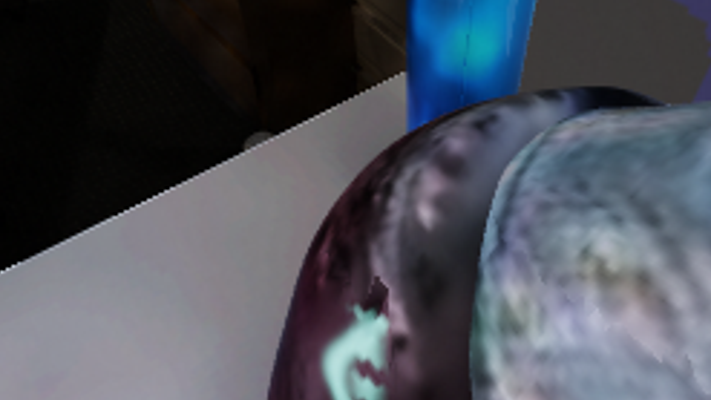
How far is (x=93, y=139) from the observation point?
156.2 centimetres

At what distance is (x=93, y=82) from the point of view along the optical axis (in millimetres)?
1714

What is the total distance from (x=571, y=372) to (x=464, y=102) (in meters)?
0.19

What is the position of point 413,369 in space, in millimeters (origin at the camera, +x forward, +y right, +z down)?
(181, 19, 52)

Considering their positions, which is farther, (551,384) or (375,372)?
(375,372)

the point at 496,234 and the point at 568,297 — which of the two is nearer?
the point at 568,297

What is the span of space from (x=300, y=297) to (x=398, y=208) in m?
0.06

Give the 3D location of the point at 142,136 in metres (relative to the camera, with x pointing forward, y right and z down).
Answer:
(1.557, -0.560, -0.176)

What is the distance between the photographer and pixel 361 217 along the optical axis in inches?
7.98

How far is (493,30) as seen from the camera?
0.28 metres

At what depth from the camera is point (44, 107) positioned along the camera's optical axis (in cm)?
165.4

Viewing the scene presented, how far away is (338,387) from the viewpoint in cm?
19.9

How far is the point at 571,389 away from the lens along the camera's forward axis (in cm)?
15.2

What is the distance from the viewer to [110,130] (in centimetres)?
157.8

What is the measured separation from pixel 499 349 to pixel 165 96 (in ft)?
5.35

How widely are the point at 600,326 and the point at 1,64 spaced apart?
6.720 ft

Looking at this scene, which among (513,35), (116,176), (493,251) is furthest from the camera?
(116,176)
